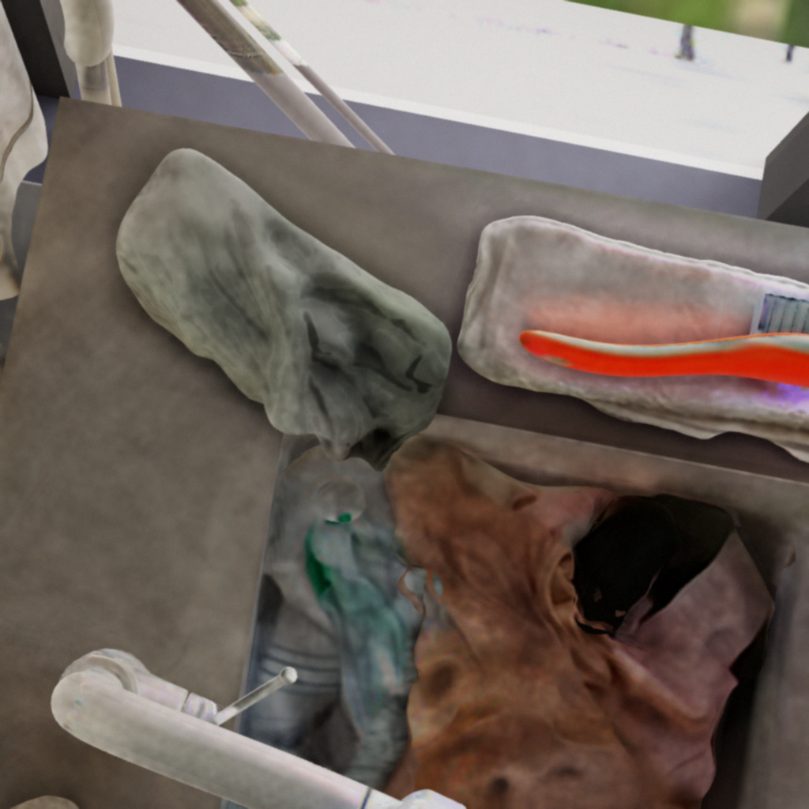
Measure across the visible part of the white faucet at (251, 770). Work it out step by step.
True size ≈ 2.8 cm
Endpoints: (239, 804), (262, 742)
Size in the image = sqrt((262 - 239)^2 + (804 - 742)^2) = 66 px
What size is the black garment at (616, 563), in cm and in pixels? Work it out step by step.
True size ≈ 7.9 cm
Endpoints: (583, 608), (662, 502)
Size in the image = sqrt((662 - 583)^2 + (608 - 502)^2) = 132 px
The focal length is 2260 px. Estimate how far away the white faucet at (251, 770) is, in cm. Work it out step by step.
Distance = focal length * true size / size in the image = 2260 * 2.8 / 66 = 95.9 cm
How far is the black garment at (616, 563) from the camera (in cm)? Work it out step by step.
Distance = focal length * true size / size in the image = 2260 * 7.9 / 132 = 135.3 cm
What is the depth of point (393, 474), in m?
1.306
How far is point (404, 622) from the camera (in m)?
1.294
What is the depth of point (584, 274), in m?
1.226
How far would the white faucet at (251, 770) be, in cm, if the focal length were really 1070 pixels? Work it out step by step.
Distance = focal length * true size / size in the image = 1070 * 2.8 / 66 = 45.4 cm
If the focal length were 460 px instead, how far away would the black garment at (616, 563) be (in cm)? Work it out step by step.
Distance = focal length * true size / size in the image = 460 * 7.9 / 132 = 27.5 cm
